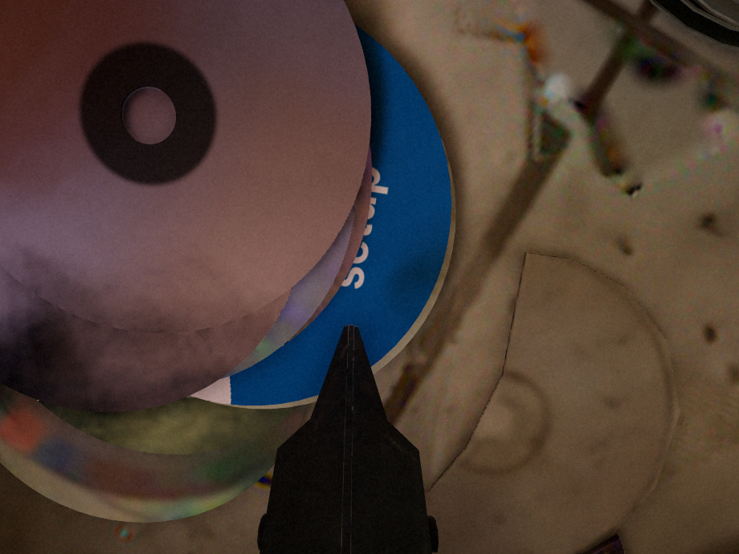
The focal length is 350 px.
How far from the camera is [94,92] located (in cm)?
9.0

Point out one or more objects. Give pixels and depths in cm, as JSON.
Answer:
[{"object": "broken transparent disc", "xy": [590, 415], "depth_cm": 11.7}]

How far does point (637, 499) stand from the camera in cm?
12.2

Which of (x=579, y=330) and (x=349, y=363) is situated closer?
(x=349, y=363)

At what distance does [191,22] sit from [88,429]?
12.7 centimetres

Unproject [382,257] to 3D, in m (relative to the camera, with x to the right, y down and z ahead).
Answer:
(0.004, -0.006, 0.103)

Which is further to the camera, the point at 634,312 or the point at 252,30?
the point at 634,312

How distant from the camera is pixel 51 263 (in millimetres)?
94

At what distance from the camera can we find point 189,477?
4.53 inches

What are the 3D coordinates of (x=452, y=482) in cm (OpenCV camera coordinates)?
(2.8, 7.0, 11.9)

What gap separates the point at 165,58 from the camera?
3.53 inches

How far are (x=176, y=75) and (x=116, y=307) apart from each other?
0.066 metres

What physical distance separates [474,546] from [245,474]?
8.4 cm

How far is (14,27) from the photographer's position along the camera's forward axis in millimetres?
88

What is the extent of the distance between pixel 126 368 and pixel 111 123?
0.069 m

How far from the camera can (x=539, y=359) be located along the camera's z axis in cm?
11.4

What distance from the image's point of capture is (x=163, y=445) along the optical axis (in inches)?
4.37
